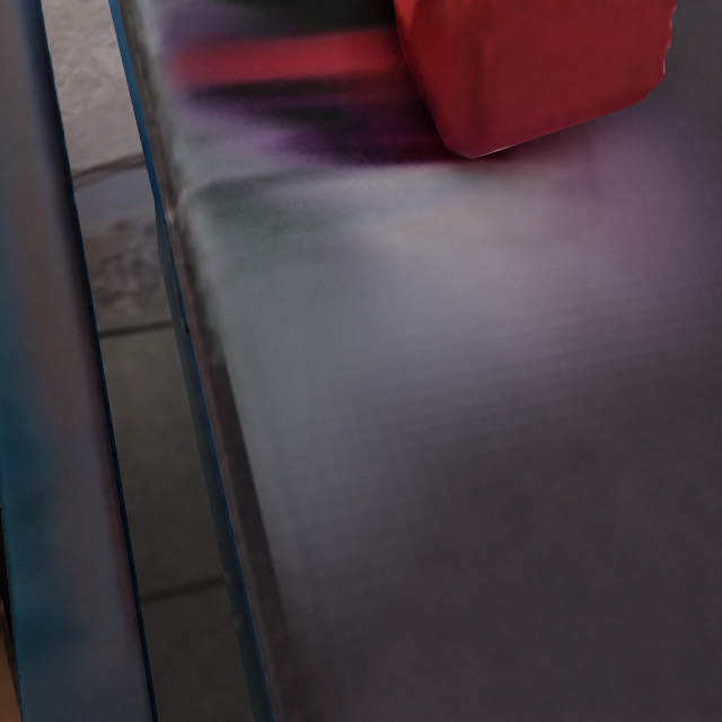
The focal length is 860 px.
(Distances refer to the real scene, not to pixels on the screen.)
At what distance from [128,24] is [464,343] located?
0.18 metres

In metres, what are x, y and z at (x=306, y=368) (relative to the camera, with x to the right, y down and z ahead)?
(-0.016, 0.002, 0.256)

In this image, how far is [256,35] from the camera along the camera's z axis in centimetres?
30.9

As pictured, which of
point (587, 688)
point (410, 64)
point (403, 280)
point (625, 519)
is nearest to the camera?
point (587, 688)

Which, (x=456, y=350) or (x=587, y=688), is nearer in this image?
(x=587, y=688)

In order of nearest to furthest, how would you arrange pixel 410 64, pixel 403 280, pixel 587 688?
pixel 587 688
pixel 403 280
pixel 410 64

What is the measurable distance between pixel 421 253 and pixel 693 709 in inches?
6.07

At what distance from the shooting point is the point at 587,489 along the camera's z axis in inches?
10.05

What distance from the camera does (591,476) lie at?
257 millimetres

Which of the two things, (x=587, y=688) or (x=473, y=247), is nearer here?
(x=587, y=688)

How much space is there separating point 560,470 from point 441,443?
3.6cm

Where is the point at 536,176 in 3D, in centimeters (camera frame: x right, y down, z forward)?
(6.1, -6.5, 30.3)

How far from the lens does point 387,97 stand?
307mm

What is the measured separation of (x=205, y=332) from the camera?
10.46 inches

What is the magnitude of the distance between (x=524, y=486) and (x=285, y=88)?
6.23 inches

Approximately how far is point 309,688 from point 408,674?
0.03m

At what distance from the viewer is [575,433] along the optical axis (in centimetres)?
26.2

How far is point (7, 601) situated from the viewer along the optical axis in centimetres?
44.7

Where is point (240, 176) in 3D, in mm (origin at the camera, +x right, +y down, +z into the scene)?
(-39, -60, 281)

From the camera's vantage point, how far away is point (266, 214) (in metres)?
0.28

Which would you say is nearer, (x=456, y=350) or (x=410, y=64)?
(x=456, y=350)

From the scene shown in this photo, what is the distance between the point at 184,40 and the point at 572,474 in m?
0.20

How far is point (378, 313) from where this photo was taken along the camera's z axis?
26.9 cm
